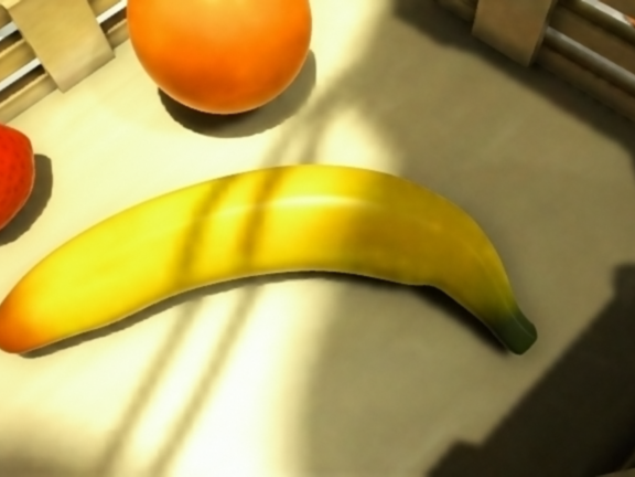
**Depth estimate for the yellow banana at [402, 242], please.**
About 7.2 in.

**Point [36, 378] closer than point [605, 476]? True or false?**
False.

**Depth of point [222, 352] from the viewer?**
About 7.9 in.

